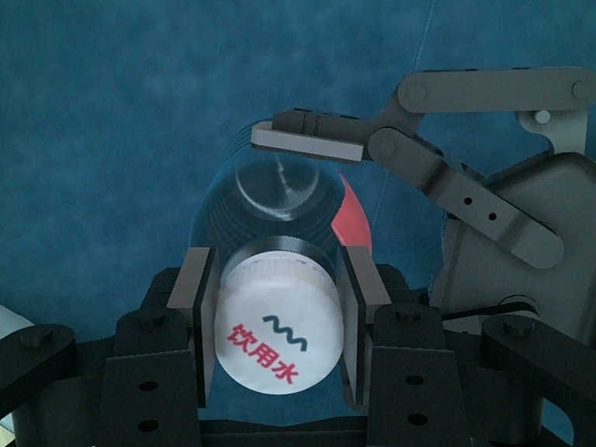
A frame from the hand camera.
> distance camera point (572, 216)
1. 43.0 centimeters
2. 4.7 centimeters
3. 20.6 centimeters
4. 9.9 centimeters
3.
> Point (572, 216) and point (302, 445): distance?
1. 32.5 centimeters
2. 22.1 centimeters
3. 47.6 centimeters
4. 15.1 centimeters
4.
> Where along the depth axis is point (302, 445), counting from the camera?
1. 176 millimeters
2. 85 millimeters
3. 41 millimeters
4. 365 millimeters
2.
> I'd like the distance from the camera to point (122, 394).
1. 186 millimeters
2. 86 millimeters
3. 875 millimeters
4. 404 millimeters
2.
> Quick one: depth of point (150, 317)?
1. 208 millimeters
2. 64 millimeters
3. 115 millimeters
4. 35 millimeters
3.
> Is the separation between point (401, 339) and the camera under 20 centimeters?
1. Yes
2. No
1.
